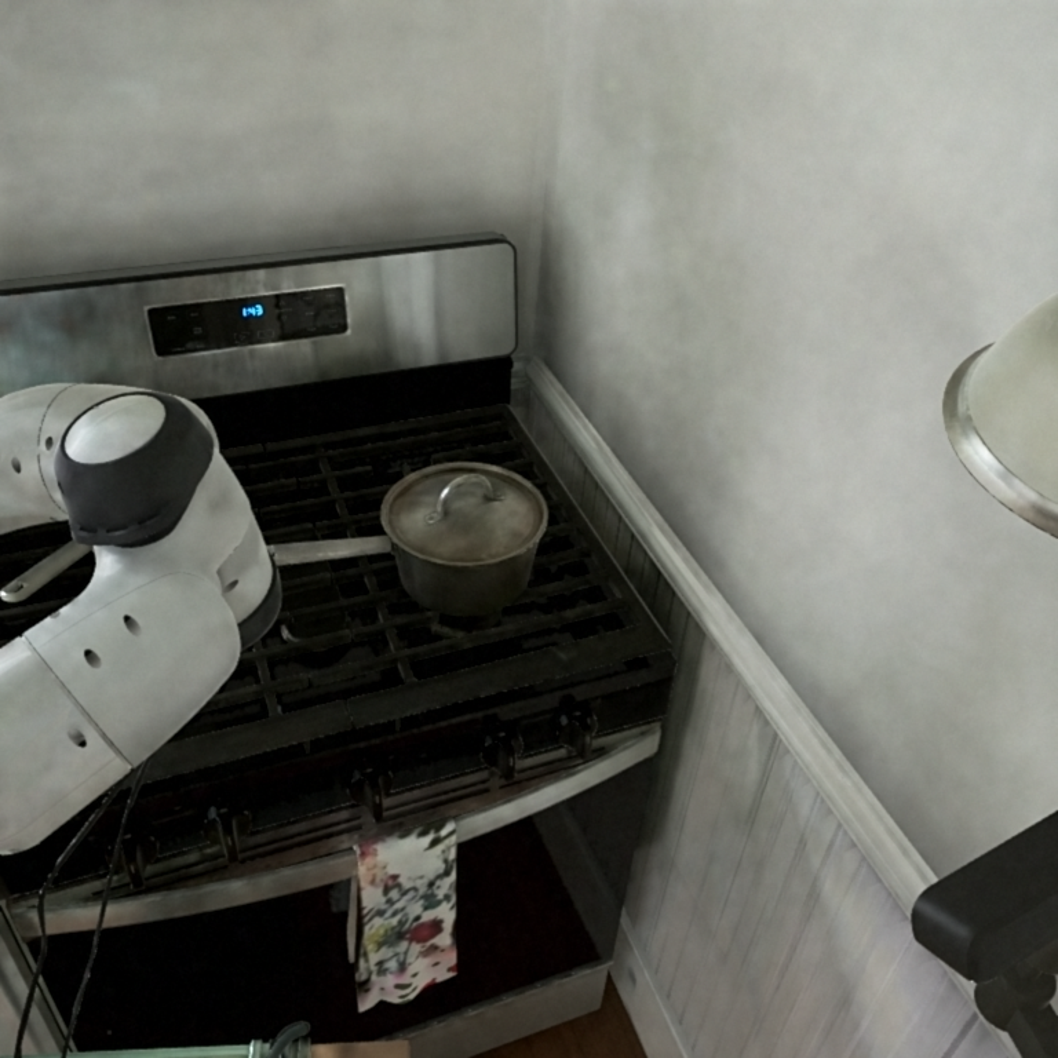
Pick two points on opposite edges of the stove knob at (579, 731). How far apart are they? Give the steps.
Actual size ~ 5.0 cm
Endpoints: (567, 746), (594, 715)
Size in pixels = sqrt((594 - 567)**2 + (746 - 715)**2) = 41 px
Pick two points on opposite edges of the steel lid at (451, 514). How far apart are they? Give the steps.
Actual size ~ 19.3 cm
Endpoints: (380, 514), (547, 514)
Size in pixels = 547 - 380 = 167 px
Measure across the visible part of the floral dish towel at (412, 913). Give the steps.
Actual size ~ 13.1 cm
Endpoints: (348, 913), (455, 913)
Size in pixels = 455 - 348 = 107 px
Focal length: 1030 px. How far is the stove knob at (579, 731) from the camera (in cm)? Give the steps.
Distance = focal length * actual size / size in pixels = 1030 * 5.0 / 41 = 125.6 cm
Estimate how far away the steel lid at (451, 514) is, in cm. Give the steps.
Distance = focal length * actual size / size in pixels = 1030 * 19.3 / 167 = 119.0 cm
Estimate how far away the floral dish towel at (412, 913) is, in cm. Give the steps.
Distance = focal length * actual size / size in pixels = 1030 * 13.1 / 107 = 126.1 cm
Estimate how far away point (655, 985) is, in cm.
167.0
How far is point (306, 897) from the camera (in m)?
1.243
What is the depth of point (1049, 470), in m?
0.503
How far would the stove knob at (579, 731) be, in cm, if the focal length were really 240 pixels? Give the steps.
Distance = focal length * actual size / size in pixels = 240 * 5.0 / 41 = 29.3 cm
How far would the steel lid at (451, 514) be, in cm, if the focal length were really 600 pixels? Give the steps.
Distance = focal length * actual size / size in pixels = 600 * 19.3 / 167 = 69.3 cm
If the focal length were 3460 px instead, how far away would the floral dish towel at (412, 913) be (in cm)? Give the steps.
Distance = focal length * actual size / size in pixels = 3460 * 13.1 / 107 = 423.6 cm
